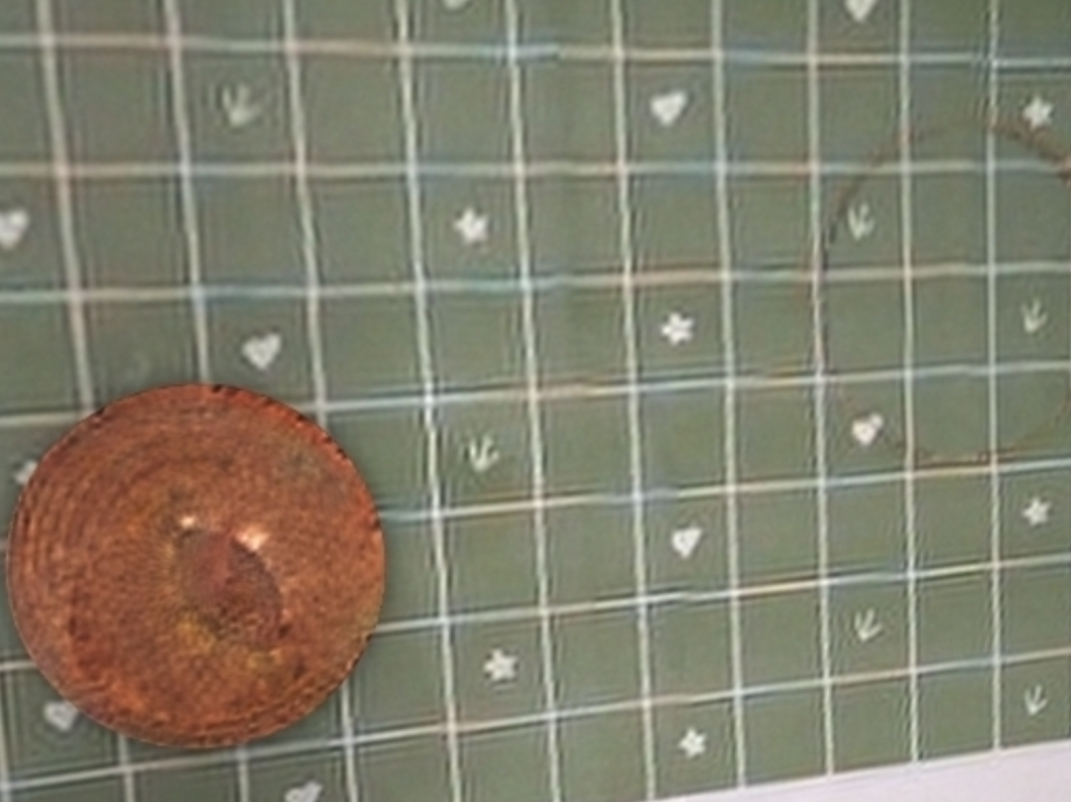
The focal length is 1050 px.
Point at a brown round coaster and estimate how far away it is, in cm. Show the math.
Location: (172, 587)
Opposite edges: (6, 565), (385, 565)
Apparent span = 385 - 6 = 379 px
Physical span ~ 15.4 cm
Depth = focal length * physical span / apparent span = 1050 * 15.4 / 379 = 42.7 cm
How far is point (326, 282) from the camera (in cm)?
44.8
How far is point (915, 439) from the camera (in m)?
0.524
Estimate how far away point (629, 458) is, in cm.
48.9
